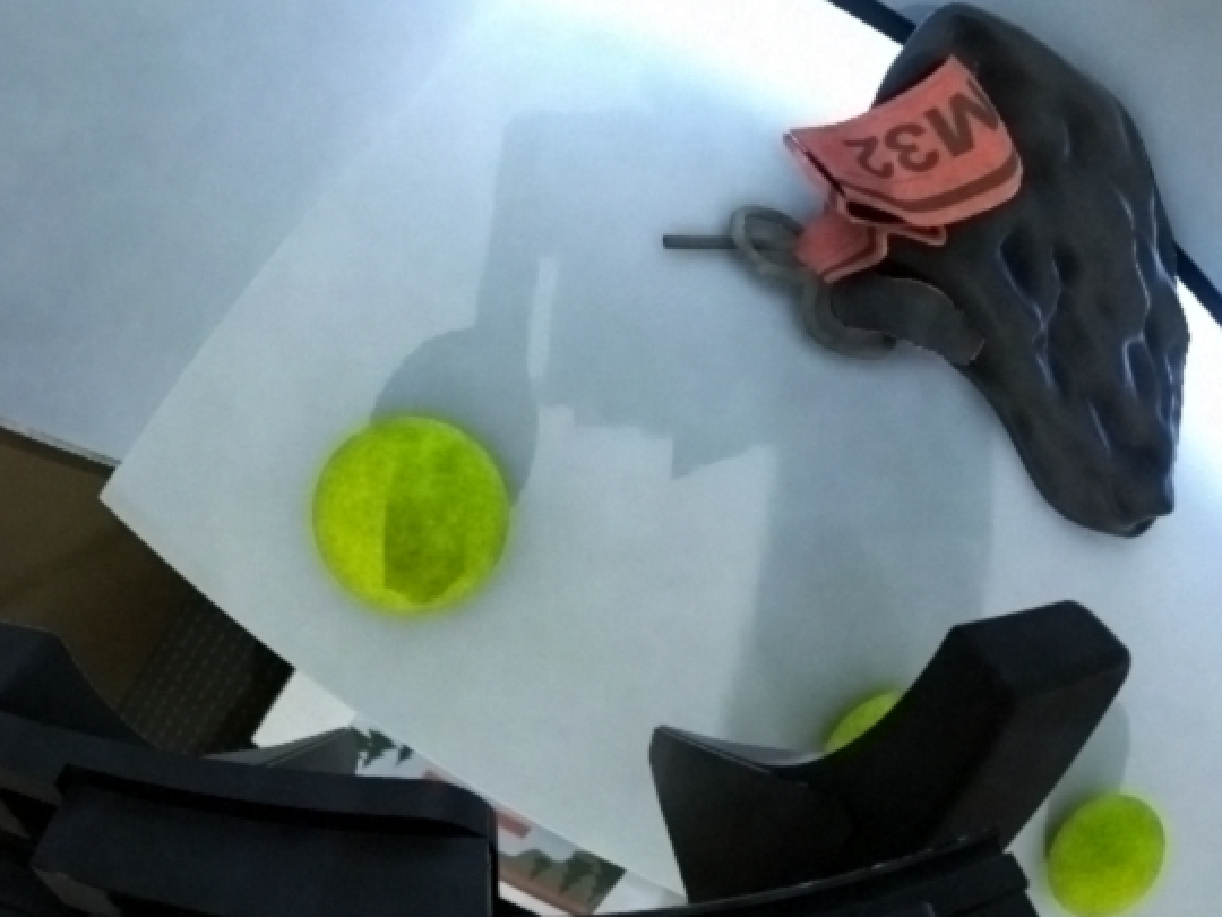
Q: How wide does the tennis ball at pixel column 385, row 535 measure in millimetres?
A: ~62 millimeters
